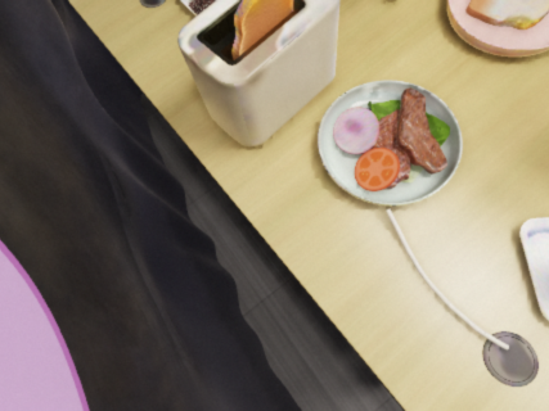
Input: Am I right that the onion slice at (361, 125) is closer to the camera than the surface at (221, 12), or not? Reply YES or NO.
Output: NO
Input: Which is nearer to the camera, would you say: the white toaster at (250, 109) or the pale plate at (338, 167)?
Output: the white toaster
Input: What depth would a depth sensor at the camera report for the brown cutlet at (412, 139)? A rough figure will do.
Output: 48 cm
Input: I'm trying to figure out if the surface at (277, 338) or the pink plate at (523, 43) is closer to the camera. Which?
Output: the pink plate at (523, 43)
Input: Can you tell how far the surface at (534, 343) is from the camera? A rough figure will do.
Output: 41 cm
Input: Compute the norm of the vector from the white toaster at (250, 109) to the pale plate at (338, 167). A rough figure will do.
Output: 17 cm
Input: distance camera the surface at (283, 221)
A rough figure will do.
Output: 49 cm
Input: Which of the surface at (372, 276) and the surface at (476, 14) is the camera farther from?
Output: the surface at (476, 14)
